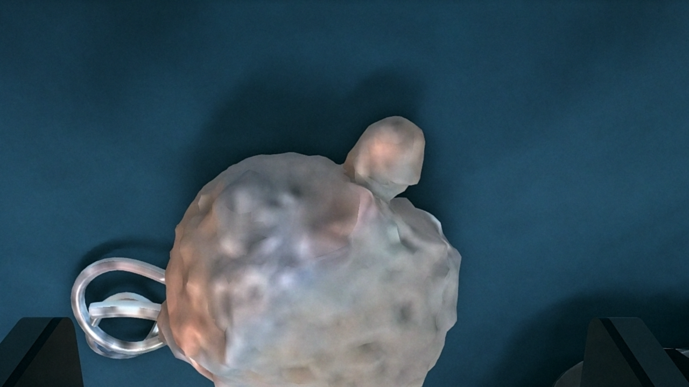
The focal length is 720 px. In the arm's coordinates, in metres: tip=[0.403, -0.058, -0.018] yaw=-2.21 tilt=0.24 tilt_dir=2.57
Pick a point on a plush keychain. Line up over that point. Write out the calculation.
Plush keychain: pixel (262, 270)
Where the gripper would land: (331, 297)
Error right in the image ≈ -0.013 m
Error up in the image ≈ 0.007 m
Image right, in the arm's axes = (cos(yaw), sin(yaw)) = (cos(-2.21), sin(-2.21)) = (-0.597, -0.803)
Image up, in the arm's axes = (-sin(yaw), cos(yaw)) = (0.803, -0.597)
Move = error right × image right + error up × image up = -0.013 × (-0.597, -0.803) + 0.007 × (0.803, -0.597) = (0.013, 0.006) m
New position = tip + move = (0.403, -0.058) + (0.013, 0.006) = (0.416, -0.052) m
Length of the move = √(0.013² + 0.006²) = 0.014 m
Lined up before moving (within 0.02 m)? 0.014 < 0.02, so yes
